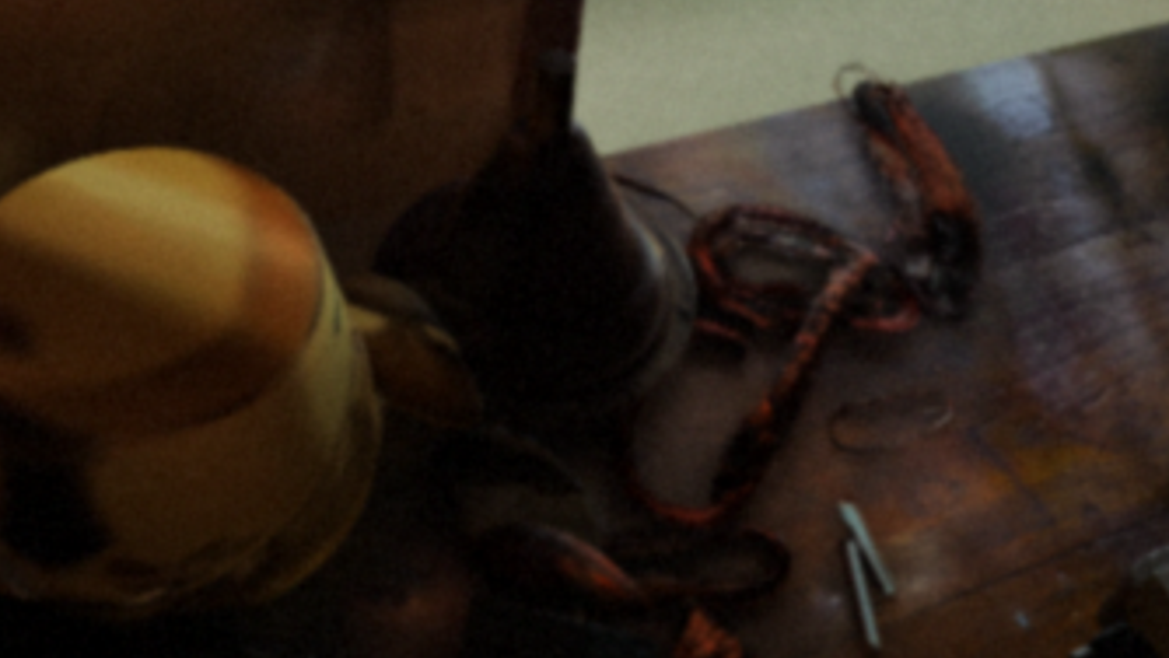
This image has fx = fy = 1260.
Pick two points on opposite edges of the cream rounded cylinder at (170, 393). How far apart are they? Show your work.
Actual span ≈ 23.8 cm
Opposite edges: (0, 203), (321, 561)
Apparent span = √((321 - 0)² + (561 - 203)²) = 481 px
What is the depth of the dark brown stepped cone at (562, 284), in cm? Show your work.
Actual span ≈ 16.6 cm
Opposite edges: (476, 168), (644, 394)
Apparent span = √((644 - 476)² + (394 - 168)²) = 282 px
Depth = focal length × actual span / apparent span = 1260 × 16.6 / 282 = 74.2 cm
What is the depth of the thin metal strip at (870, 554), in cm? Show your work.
Actual span ≈ 6.0 cm
Opposite edges: (840, 497), (889, 591)
Apparent span = √((889 - 840)² + (591 - 497)²) = 106 px
Depth = focal length × actual span / apparent span = 1260 × 6.0 / 106 = 71.3 cm
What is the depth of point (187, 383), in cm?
55.5
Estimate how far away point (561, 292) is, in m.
0.707
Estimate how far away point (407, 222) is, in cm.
80.4
